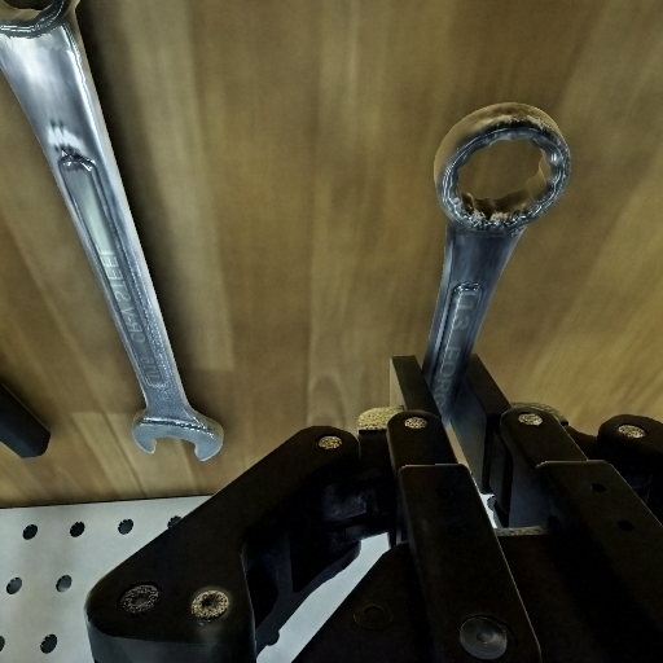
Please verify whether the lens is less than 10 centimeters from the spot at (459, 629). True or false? true
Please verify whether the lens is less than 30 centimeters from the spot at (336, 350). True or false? true
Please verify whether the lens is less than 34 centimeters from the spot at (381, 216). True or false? true
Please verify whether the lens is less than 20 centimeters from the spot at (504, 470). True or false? true
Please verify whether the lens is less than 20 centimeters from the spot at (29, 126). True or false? true
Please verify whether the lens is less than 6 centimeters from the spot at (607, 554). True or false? false
